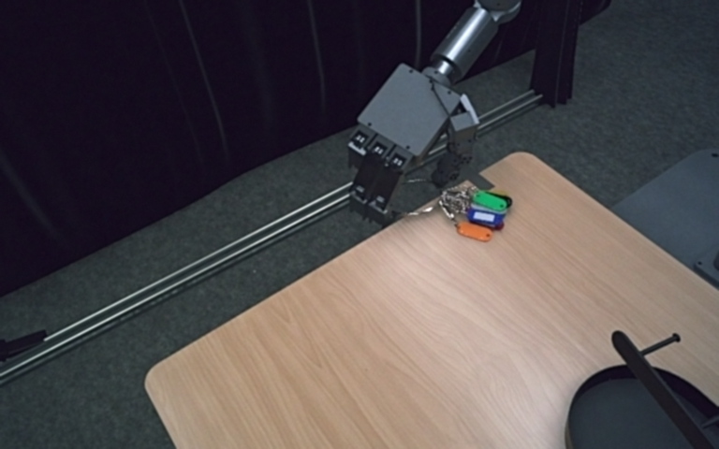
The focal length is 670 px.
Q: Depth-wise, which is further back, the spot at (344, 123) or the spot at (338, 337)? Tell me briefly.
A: The spot at (344, 123) is more distant.
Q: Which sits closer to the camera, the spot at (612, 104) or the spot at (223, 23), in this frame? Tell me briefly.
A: The spot at (223, 23).
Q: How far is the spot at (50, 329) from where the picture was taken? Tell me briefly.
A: Looks like 1.65 meters.
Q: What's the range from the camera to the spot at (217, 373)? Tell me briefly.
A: Somewhere near 0.77 meters.
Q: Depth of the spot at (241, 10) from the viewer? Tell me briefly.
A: The depth is 1.53 meters.
